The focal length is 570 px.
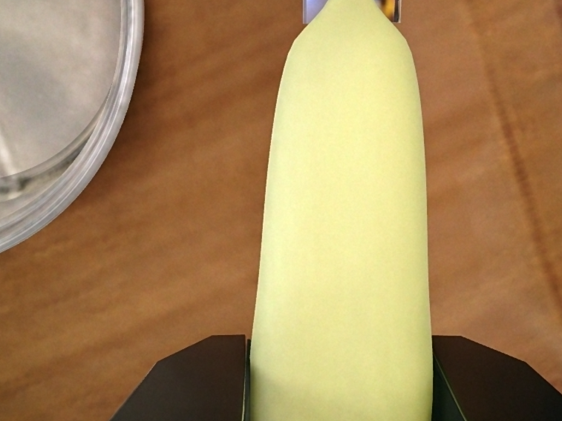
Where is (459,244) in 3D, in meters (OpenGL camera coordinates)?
(0.043, -0.008, -0.139)

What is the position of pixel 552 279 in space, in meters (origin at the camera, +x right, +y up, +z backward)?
(0.068, -0.017, -0.142)

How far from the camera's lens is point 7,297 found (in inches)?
5.54

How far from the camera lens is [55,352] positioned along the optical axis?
0.478 ft

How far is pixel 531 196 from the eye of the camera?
0.444 feet

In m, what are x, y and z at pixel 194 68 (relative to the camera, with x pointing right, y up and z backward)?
(-0.019, 0.031, -0.125)

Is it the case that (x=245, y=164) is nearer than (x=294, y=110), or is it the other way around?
(x=294, y=110)

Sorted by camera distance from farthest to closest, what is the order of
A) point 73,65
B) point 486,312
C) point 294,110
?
1. point 486,312
2. point 73,65
3. point 294,110

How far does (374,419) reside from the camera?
6.2cm

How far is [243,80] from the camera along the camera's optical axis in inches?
4.95

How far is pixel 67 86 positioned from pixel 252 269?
0.196 ft

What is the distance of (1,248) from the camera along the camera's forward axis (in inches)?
4.03

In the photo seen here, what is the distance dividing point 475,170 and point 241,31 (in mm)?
62

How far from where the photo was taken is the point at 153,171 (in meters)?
0.132

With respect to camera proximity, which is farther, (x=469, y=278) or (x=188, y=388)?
(x=469, y=278)

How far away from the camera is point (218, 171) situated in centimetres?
13.2

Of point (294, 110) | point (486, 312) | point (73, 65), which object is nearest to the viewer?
point (294, 110)

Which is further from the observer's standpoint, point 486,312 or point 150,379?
point 486,312

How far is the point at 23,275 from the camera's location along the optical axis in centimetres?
13.9

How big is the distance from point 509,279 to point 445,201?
0.027 meters

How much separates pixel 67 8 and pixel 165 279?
65 millimetres

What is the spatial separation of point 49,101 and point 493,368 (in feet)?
0.342

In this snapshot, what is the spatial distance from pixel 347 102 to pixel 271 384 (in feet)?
0.105
